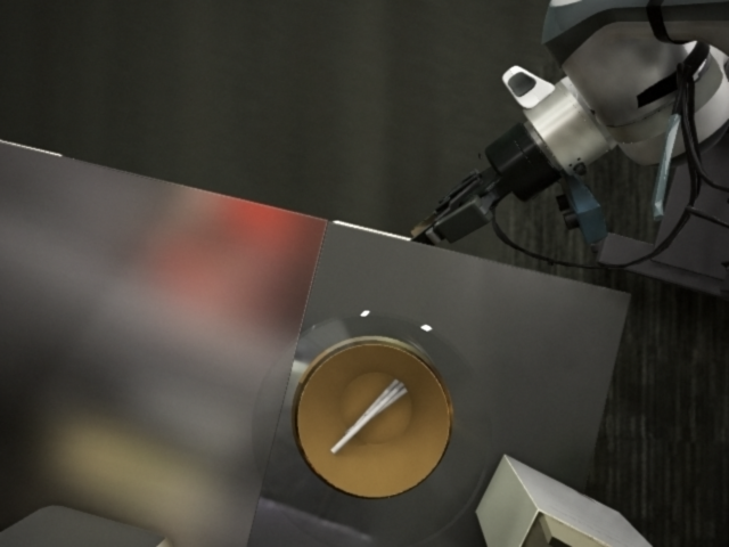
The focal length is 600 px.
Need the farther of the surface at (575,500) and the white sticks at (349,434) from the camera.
The surface at (575,500)
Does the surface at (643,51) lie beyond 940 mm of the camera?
No
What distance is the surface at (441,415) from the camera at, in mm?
397 mm
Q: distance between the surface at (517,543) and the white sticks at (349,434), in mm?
152 mm
